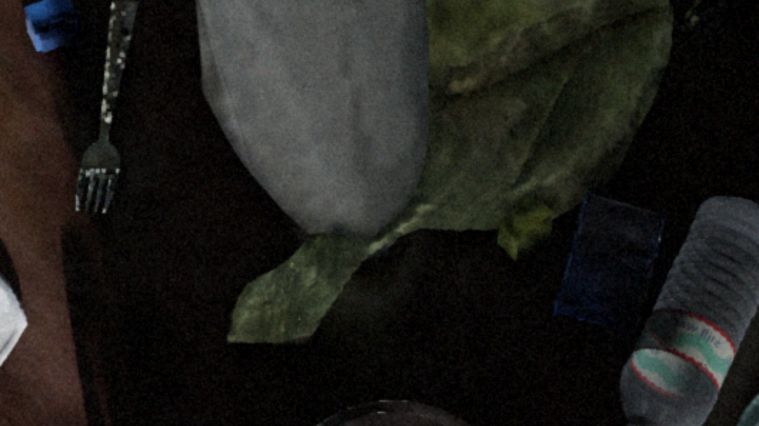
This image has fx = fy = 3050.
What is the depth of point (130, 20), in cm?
219.7
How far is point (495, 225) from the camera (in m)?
2.097
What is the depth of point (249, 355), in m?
2.048
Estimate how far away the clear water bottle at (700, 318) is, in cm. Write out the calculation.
Real span ≈ 6.2 cm
Opposite edges: (657, 298), (743, 338)
Span in pixels = √((743 - 657)² + (338 - 298)²) = 95 px
Depth = focal length · real span / span in pixels = 3050 · 6.2 / 95 = 199.1 cm
